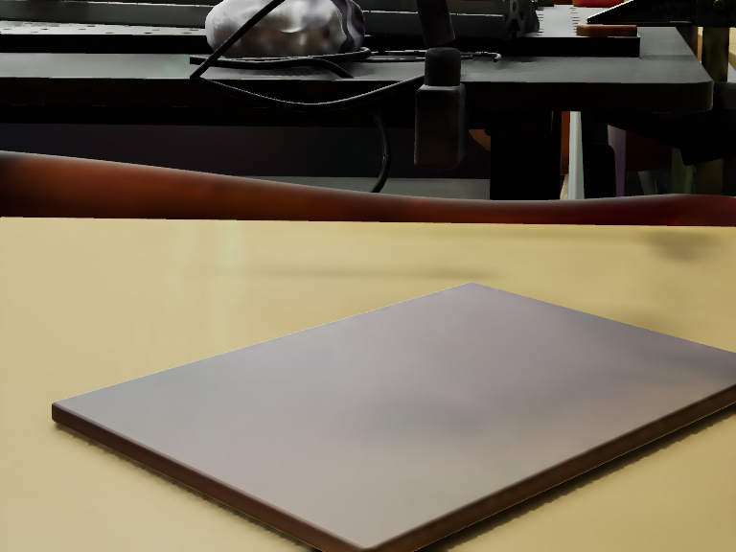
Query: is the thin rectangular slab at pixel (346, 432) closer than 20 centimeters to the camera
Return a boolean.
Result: false
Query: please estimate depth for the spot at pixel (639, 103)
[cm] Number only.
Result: 97.5
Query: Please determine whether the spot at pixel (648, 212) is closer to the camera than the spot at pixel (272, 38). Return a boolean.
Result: true
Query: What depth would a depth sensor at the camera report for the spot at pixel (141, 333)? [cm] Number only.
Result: 50.6
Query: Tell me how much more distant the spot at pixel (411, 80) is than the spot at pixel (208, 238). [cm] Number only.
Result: 34.2
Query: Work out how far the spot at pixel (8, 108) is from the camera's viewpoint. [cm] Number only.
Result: 130.0
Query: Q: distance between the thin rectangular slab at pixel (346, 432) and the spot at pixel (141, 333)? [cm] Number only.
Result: 12.3
